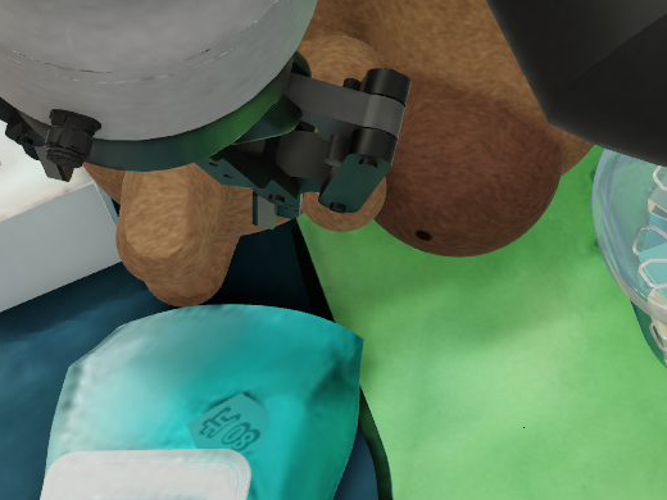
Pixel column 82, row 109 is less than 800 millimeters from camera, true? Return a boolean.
True

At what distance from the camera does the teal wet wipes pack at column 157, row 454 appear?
The camera is 682 millimeters from the teal wet wipes pack at column 157, row 454.

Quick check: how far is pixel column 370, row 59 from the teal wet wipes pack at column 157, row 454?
That's roughly 155 millimeters.

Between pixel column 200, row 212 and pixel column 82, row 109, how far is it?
About 248 millimeters, straight-line.

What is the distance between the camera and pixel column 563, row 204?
746 millimeters, roughly.

